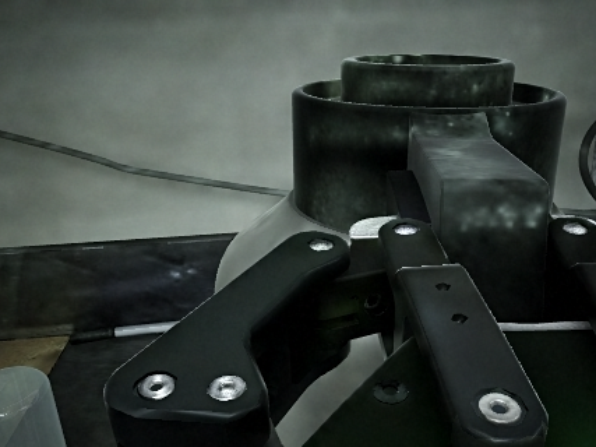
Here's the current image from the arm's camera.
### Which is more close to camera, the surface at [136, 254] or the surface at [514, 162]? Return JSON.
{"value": "surface at [514, 162]"}

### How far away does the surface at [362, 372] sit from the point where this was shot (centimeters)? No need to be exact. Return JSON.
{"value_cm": 17}

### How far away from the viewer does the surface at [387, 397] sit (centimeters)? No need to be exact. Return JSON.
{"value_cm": 8}

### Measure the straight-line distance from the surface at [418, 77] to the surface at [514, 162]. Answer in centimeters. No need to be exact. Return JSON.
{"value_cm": 6}

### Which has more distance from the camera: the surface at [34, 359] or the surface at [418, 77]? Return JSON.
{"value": "surface at [34, 359]"}

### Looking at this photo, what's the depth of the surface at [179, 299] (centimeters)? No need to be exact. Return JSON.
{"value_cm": 68}

